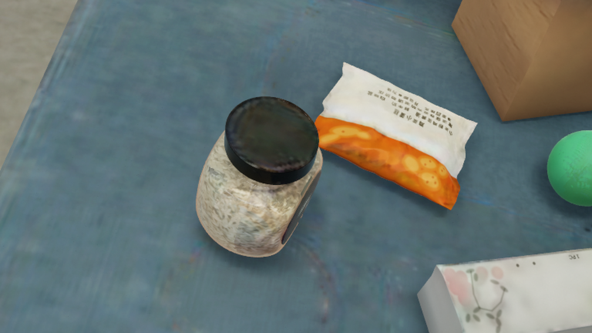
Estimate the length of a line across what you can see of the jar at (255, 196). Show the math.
Physical span ~ 7.9 cm
Endpoints: (198, 186), (307, 205)
Span in pixels = sqrt((307 - 198)**2 + (205 - 186)**2) = 111 px
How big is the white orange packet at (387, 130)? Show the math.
Physical span ~ 12.8 cm
Endpoints: (323, 101), (462, 165)
Span in pixels = sqrt((462 - 323)**2 + (165 - 101)**2) = 153 px
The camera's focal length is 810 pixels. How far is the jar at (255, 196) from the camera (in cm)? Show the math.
Depth = focal length * physical span / span in pixels = 810 * 7.9 / 111 = 57.6 cm
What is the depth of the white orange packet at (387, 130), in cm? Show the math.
Depth = focal length * physical span / span in pixels = 810 * 12.8 / 153 = 67.8 cm
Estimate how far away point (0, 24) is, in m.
1.683
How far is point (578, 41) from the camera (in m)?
0.657
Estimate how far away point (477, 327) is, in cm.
54.7
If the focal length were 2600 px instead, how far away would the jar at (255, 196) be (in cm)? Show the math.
Depth = focal length * physical span / span in pixels = 2600 * 7.9 / 111 = 185.0 cm
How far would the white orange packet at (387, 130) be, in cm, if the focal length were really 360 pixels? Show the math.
Depth = focal length * physical span / span in pixels = 360 * 12.8 / 153 = 30.1 cm
